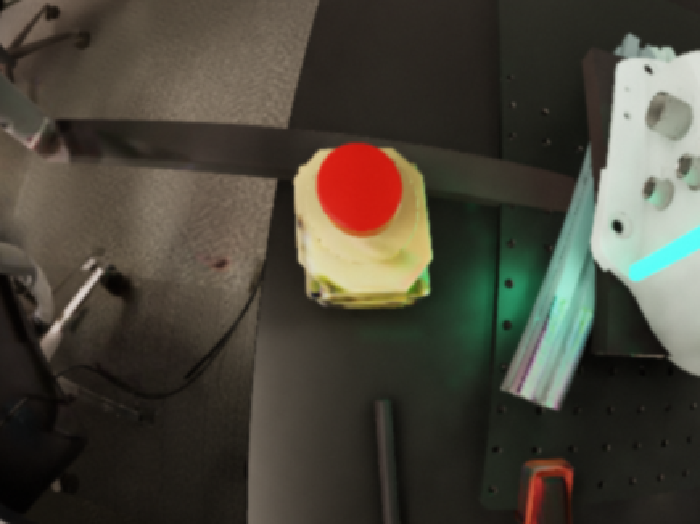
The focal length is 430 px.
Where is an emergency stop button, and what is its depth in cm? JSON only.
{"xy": [335, 195], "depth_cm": 17.2}
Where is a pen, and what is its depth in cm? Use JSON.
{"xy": [388, 494], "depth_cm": 22.7}
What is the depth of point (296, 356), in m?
0.246
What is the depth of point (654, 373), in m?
0.255
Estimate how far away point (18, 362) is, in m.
0.522
